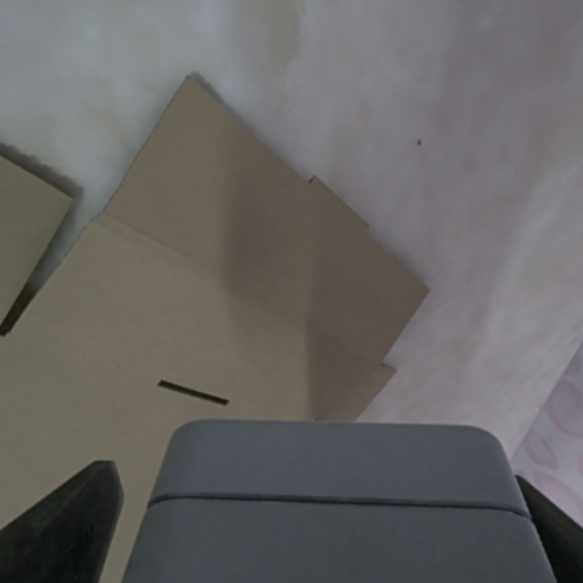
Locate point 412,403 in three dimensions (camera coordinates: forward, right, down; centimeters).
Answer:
(28.0, 8.8, 8.0)

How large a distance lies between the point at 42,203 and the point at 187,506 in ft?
0.33

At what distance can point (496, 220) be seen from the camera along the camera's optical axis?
0.648 feet

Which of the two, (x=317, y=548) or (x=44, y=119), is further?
(x=44, y=119)

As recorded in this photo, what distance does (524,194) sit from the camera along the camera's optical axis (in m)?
0.19

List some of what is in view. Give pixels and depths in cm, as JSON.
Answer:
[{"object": "flat gray block", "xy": [365, 525], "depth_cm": 6.1}]

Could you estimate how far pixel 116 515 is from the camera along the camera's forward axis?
98 mm

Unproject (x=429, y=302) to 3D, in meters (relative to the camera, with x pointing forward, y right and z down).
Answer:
(0.218, 0.078, 0.006)

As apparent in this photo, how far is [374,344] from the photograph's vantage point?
0.20 meters

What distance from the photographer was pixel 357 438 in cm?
7.3

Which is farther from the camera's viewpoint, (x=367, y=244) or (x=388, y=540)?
(x=367, y=244)

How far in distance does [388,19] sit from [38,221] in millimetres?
127

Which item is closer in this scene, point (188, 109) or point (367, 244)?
point (188, 109)

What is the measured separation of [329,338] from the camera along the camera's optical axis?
0.593 ft

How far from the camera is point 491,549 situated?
0.190ft

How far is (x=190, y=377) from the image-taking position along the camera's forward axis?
0.554 feet

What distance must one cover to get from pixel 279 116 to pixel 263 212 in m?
0.03

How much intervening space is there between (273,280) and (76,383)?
0.277 ft
